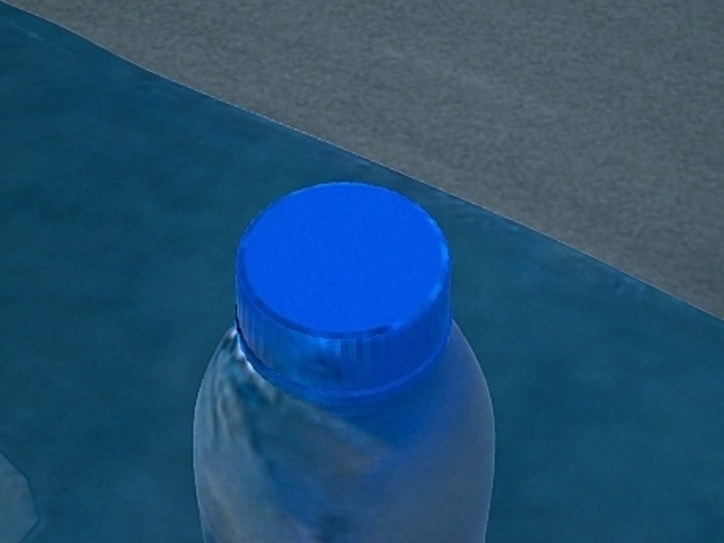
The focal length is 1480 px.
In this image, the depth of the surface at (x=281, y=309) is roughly 26.0 cm.
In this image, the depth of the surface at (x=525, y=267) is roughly 54.7 cm.
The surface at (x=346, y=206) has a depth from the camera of 27.7 cm.
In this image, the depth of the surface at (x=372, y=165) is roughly 58.1 cm.
